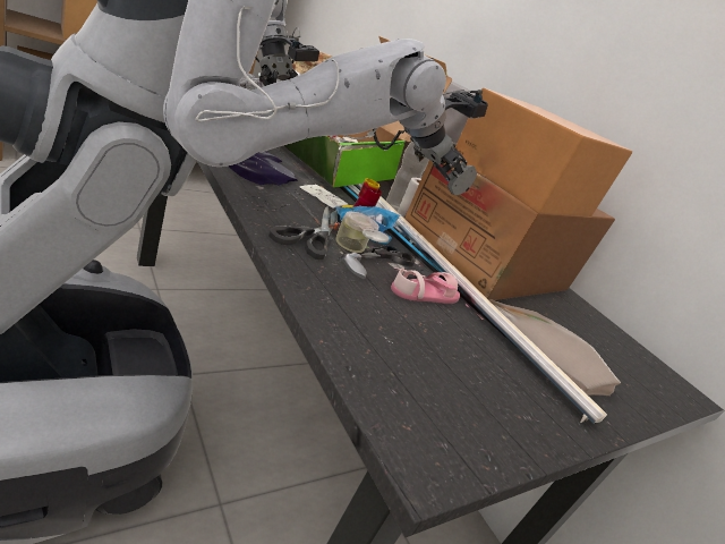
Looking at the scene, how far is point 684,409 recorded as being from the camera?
893 mm

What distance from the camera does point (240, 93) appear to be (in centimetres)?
58.7

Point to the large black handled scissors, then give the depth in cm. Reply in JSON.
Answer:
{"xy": [303, 231], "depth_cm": 91.9}

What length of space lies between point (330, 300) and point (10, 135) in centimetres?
55.3

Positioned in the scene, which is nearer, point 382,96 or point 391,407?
point 391,407

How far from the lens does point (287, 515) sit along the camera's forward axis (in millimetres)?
1245

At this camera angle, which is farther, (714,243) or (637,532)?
(637,532)

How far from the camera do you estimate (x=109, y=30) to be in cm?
71.4

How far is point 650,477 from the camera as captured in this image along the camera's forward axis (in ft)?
3.55

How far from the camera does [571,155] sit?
827 millimetres

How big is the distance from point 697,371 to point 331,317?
0.81 meters

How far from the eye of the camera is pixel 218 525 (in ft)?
3.81

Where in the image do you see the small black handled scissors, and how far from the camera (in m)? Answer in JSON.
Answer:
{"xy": [386, 251], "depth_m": 0.984}

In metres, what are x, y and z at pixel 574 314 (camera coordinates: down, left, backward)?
(0.096, -0.479, -1.089)

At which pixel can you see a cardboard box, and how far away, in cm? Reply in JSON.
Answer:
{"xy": [546, 181], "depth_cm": 86.4}

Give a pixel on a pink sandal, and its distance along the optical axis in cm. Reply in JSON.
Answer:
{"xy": [427, 287], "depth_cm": 91.0}

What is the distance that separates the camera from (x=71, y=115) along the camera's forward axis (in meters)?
0.76

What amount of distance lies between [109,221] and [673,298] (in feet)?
3.75

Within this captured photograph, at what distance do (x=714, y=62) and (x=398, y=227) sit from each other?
2.413 ft

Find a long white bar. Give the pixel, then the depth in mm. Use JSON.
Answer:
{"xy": [526, 346], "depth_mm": 819}

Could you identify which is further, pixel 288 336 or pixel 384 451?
pixel 288 336

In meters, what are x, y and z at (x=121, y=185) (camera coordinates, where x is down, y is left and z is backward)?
(-0.144, 0.401, -0.805)
